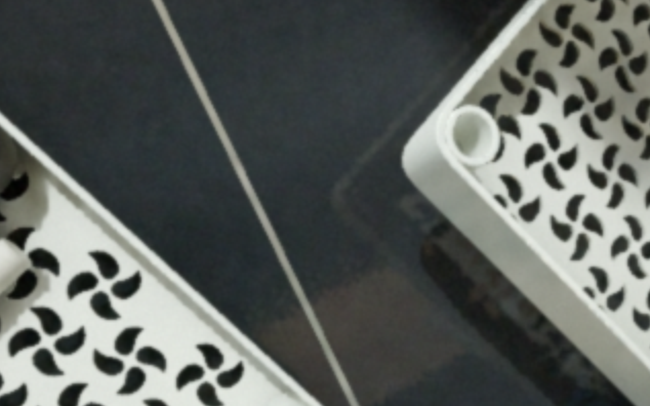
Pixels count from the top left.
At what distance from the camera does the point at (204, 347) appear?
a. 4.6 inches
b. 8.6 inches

b

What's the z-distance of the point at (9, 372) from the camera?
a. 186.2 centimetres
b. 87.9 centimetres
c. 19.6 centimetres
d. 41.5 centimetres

c

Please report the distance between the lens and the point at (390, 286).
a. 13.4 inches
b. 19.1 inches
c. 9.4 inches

c

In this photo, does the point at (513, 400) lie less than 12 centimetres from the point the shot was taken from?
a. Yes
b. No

b

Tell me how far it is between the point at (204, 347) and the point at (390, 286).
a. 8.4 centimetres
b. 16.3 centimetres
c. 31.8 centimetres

a

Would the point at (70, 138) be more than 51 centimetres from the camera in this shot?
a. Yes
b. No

b

